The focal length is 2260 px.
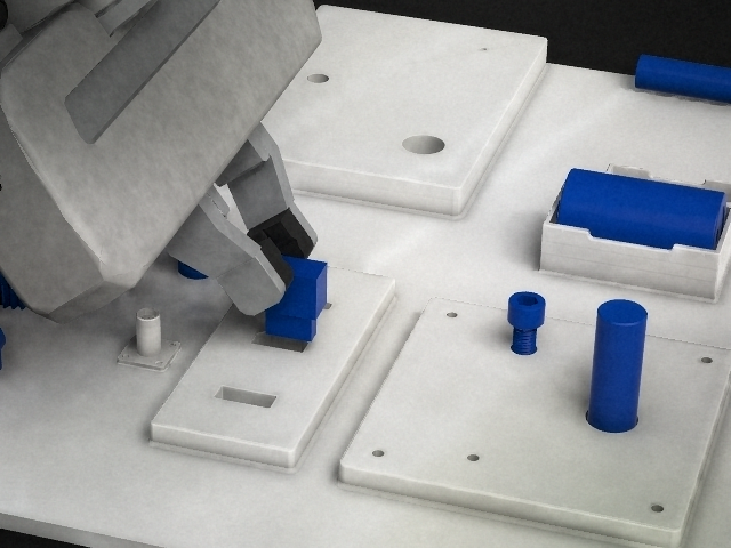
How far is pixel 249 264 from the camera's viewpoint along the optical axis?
0.741 metres

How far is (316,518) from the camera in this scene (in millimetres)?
704

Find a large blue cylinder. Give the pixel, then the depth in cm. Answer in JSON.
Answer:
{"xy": [621, 201], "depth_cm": 82.8}

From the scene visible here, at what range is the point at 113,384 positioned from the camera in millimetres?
768

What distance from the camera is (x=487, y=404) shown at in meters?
0.748

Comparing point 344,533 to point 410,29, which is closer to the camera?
point 344,533

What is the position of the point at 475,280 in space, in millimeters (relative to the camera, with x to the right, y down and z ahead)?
(41, 2, 834)

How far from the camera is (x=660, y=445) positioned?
73.0 centimetres

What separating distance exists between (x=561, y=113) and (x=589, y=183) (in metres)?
0.128

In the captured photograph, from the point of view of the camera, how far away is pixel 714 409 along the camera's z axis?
74.9cm

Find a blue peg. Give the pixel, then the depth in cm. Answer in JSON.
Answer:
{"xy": [618, 329], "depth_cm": 71.6}

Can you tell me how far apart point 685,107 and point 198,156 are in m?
0.313

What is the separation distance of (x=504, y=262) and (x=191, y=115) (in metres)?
0.169

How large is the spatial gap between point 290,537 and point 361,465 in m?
0.036

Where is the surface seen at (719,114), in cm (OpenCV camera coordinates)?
(15.0, -6.8, 96.0)

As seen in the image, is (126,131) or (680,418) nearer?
(126,131)

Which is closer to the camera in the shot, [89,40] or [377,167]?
[89,40]

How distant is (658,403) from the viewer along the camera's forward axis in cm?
75.1

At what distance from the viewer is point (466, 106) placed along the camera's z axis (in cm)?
92.9

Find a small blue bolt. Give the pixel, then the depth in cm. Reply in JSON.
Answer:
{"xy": [522, 315], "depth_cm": 76.5}
